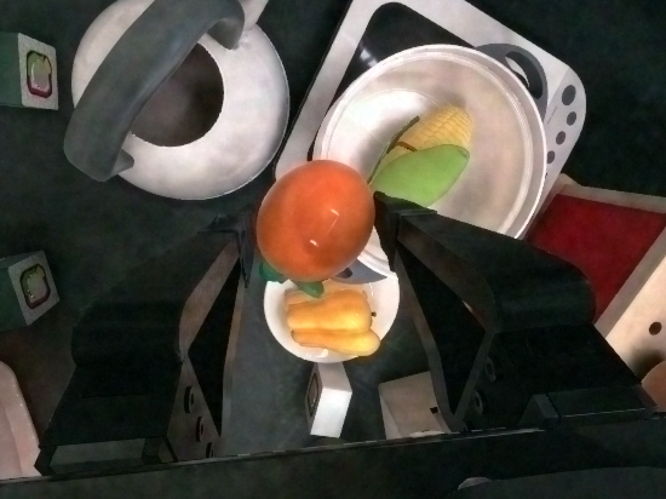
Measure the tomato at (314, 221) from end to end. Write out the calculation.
Physical size ≈ 4.5 cm
Opposite edges: (293, 281), (337, 161)
Apparent size = √((337 − 293)² + (281 − 161)²) = 128 px
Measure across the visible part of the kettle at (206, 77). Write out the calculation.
Physical size ≈ 10.9 cm
Opposite edges: (71, 77), (286, 77)
Apparent size = 286 − 71 = 215 px
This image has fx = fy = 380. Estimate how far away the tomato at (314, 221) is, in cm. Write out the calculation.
Distance = focal length × physical size / apparent size = 380 × 4.5 / 128 = 13.4 cm
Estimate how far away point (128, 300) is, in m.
0.075
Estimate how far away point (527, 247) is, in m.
0.086
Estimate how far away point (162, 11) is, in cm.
12.9
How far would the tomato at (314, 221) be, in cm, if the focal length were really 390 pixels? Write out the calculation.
Distance = focal length × physical size / apparent size = 390 × 4.5 / 128 = 13.7 cm
